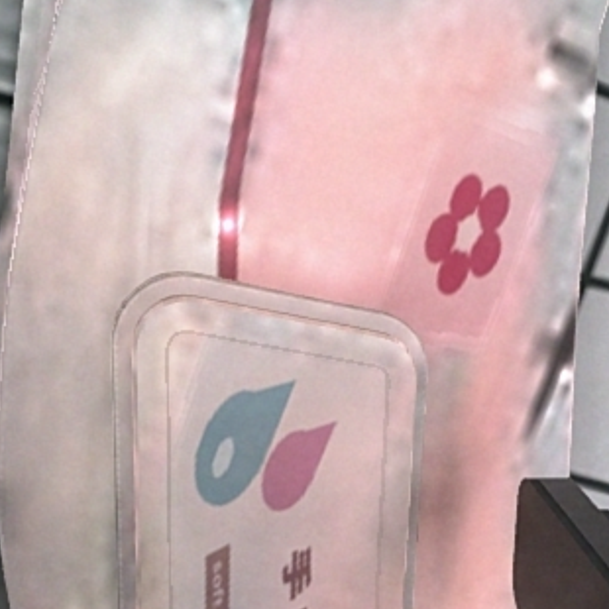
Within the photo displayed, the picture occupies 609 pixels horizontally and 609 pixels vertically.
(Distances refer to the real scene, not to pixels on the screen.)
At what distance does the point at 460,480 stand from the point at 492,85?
6.8 centimetres

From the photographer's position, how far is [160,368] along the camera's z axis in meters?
0.15

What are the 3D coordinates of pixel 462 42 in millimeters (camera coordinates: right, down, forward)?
(26, -43, 159)

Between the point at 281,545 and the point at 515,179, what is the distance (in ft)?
0.24

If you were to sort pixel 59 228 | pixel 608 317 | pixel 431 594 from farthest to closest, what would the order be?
pixel 608 317 > pixel 431 594 > pixel 59 228

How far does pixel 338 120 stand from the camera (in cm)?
15.5

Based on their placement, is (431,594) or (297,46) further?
(431,594)

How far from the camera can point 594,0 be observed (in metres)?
0.17

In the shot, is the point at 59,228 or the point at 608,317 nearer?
the point at 59,228

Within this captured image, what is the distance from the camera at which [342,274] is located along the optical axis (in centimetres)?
15.6

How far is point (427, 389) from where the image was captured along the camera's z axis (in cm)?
16.5

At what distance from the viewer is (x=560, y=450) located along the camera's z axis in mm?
179

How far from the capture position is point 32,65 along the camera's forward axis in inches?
6.07

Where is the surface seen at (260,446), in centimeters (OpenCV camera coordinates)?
(-0.7, 2.3, 15.3)

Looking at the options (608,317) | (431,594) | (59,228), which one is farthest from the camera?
(608,317)

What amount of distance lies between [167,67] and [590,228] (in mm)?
92

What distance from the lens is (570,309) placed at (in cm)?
17.3

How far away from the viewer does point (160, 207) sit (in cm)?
14.8

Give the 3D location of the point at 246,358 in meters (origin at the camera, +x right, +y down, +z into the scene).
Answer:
(-0.009, 0.008, 0.149)

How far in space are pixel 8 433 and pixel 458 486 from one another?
0.08 m

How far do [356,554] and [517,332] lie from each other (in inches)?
1.86
